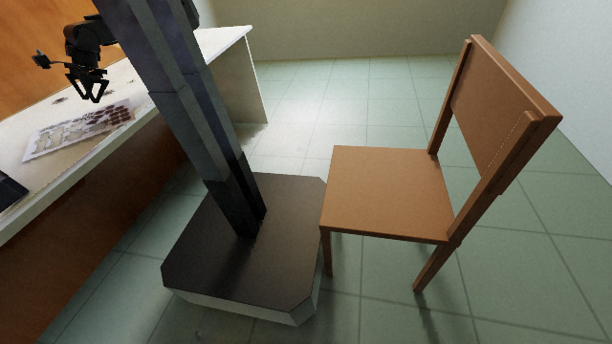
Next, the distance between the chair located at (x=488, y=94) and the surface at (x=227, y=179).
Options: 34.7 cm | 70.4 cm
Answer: 70.4 cm
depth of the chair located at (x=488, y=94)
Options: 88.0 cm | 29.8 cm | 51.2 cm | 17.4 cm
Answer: 51.2 cm
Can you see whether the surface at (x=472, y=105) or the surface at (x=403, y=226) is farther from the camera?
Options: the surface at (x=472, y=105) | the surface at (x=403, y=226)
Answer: the surface at (x=403, y=226)
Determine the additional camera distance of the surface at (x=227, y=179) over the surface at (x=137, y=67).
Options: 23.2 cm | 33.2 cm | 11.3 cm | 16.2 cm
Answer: 23.2 cm
